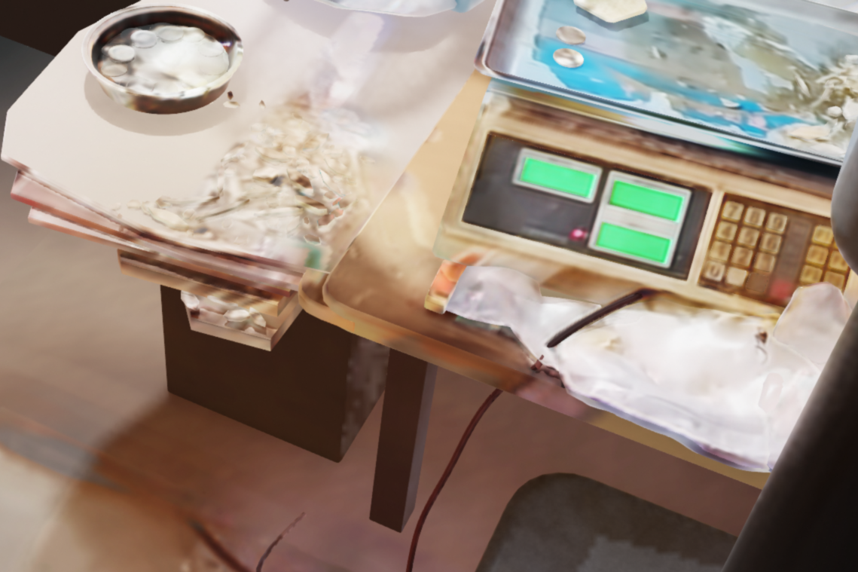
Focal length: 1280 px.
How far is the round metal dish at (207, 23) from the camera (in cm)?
116.0
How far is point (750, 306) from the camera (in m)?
0.986
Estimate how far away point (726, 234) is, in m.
0.988
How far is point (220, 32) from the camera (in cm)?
122.8
